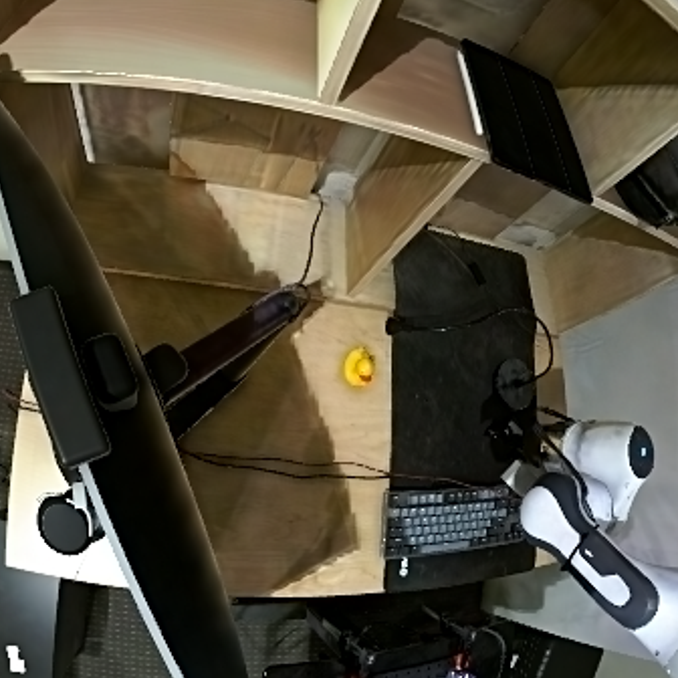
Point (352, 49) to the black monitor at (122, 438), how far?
It comes to 372 millimetres.
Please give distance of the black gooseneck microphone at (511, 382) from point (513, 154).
619 millimetres or so.
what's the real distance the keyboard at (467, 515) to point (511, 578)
996 millimetres
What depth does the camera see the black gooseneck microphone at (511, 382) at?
Approximately 971 millimetres.
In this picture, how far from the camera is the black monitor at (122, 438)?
About 237 millimetres from the camera.
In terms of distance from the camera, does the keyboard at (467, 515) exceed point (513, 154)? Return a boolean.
True
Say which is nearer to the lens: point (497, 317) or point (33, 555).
The closer one is point (33, 555).
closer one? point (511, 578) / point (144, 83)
Pretty sure it's point (144, 83).
